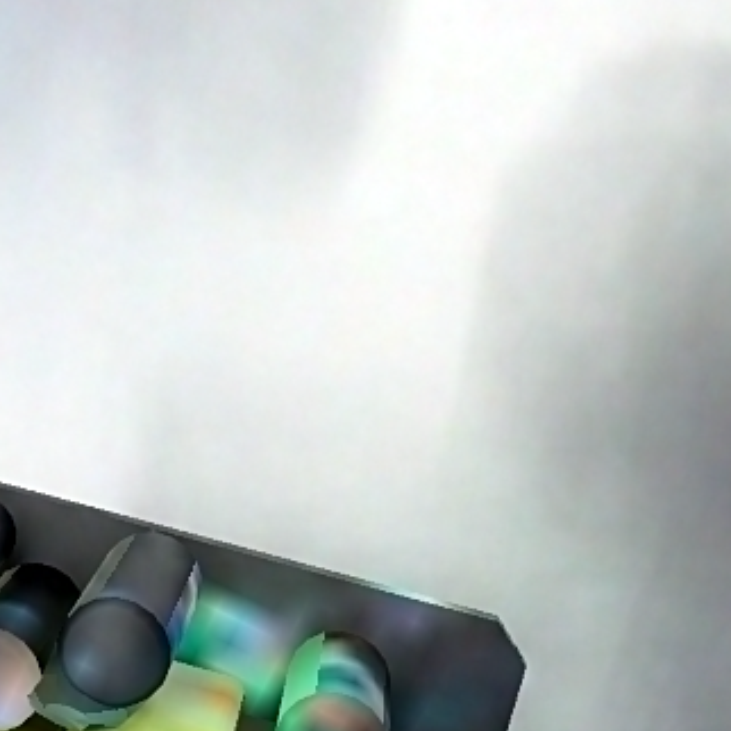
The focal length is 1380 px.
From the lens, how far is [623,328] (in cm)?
15.2

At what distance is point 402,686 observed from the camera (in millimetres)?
109

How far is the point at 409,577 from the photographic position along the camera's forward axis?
15.8cm

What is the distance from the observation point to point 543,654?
159 millimetres

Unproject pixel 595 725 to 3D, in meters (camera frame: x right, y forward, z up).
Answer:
(0.026, 0.160, -0.041)

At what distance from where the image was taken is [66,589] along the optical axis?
0.106 m

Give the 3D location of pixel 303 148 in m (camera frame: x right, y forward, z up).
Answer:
(-0.007, 0.149, 0.023)

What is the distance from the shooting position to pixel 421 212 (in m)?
0.150

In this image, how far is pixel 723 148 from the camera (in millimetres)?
148

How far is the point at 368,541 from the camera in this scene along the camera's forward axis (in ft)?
0.515

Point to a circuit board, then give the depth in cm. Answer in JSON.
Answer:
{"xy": [98, 689], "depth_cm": 9.4}
